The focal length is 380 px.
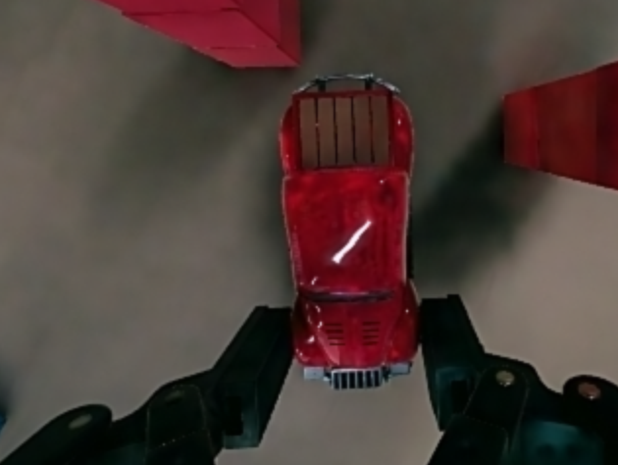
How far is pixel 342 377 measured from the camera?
15.4cm

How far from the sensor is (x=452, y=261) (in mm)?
178

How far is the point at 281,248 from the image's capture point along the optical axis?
7.61 inches

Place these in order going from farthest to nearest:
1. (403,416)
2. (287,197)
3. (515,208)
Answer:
1. (403,416)
2. (515,208)
3. (287,197)

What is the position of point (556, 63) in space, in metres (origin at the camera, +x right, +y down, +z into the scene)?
(0.115, -0.078, 0.143)

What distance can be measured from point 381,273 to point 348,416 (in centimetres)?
11.4

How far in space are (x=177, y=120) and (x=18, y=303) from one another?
11.5 cm

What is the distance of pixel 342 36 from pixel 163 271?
0.140 metres

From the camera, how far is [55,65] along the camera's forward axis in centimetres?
19.1

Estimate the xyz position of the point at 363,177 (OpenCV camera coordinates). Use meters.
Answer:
(0.019, -0.018, 0.115)

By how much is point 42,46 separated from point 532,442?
0.790ft

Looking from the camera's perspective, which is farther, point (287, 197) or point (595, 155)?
point (287, 197)

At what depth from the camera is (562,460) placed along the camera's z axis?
0.090 meters

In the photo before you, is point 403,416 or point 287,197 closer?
point 287,197

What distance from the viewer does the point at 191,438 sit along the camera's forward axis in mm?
96

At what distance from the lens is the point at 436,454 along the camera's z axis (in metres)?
0.078

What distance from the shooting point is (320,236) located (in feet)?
0.399
